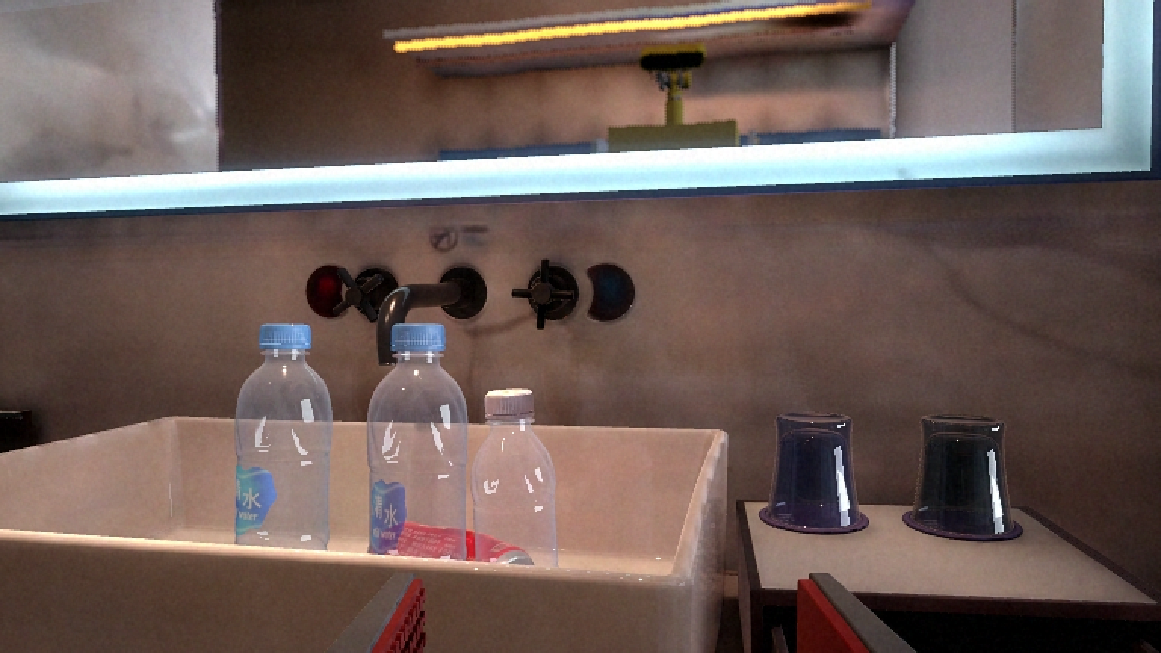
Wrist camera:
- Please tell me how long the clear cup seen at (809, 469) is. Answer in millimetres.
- ~99 mm.
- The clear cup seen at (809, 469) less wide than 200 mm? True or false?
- True.
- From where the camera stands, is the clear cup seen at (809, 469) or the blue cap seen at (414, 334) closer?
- The blue cap.
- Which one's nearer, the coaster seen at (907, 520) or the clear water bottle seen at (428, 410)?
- The clear water bottle.
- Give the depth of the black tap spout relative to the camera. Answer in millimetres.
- ~841 mm.
